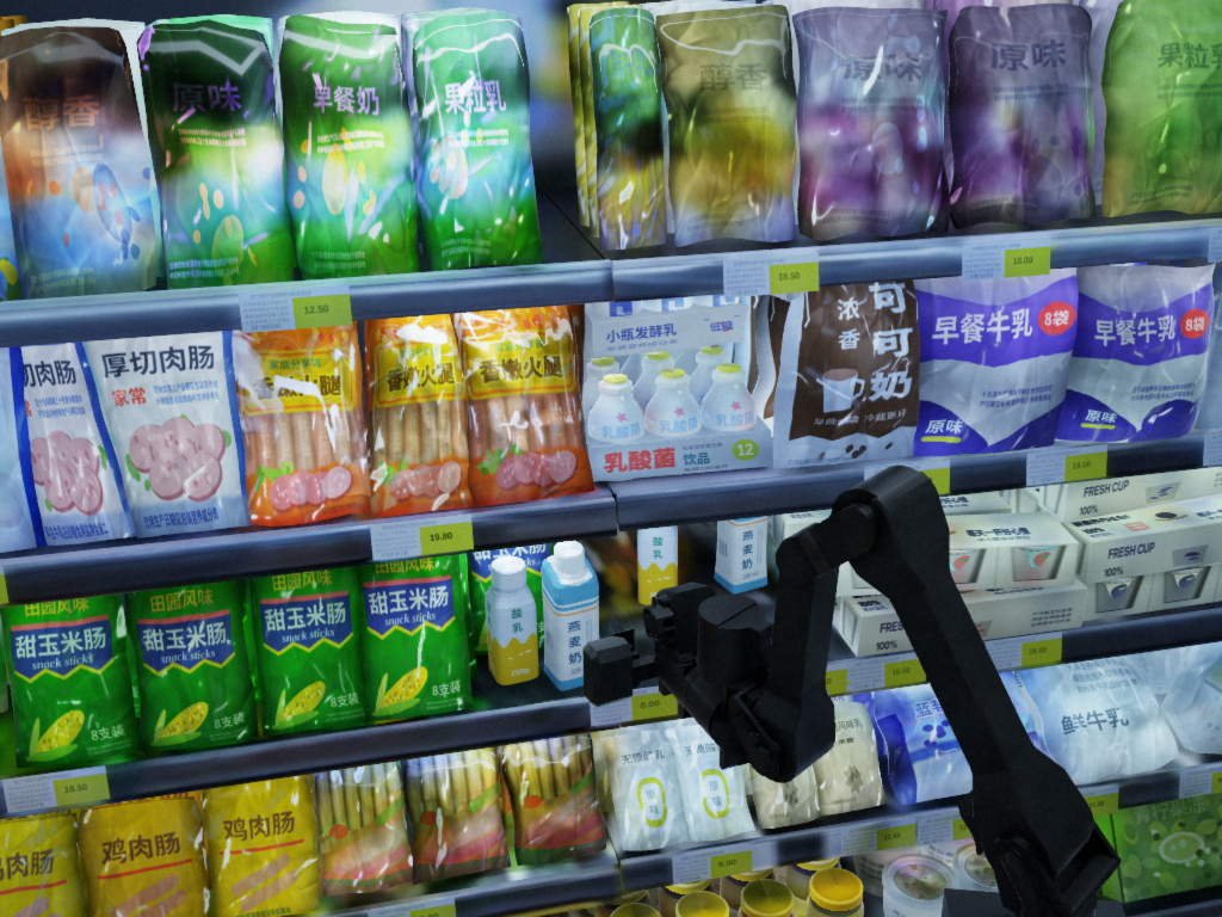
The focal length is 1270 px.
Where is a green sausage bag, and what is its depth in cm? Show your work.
Pixel: (429, 592)
Edge pixels: (361, 642), (466, 633)
Apparent size = sqrt((466 - 361)^2 + (642 - 633)^2) = 105 px
Physical size: about 10.5 cm
Distance = focal length * physical size / apparent size = 1270 * 10.5 / 105 = 127.0 cm
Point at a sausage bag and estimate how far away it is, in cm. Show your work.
Pixel: (426, 456)
Edge pixels: (368, 418), (467, 412)
Apparent size = sqrt((467 - 368)^2 + (418 - 412)^2) = 99 px
Physical size: about 9.3 cm
Distance = focal length * physical size / apparent size = 1270 * 9.3 / 99 = 119.3 cm
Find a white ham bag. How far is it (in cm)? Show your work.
Pixel: (190, 490)
Edge pixels: (114, 439), (240, 425)
Apparent size = sqrt((240 - 114)^2 + (439 - 425)^2) = 127 px
Physical size: about 11.2 cm
Distance = focal length * physical size / apparent size = 1270 * 11.2 / 127 = 112.0 cm
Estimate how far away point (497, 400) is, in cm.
121.2
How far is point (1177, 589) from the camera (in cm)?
145.2
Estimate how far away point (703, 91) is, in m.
1.152
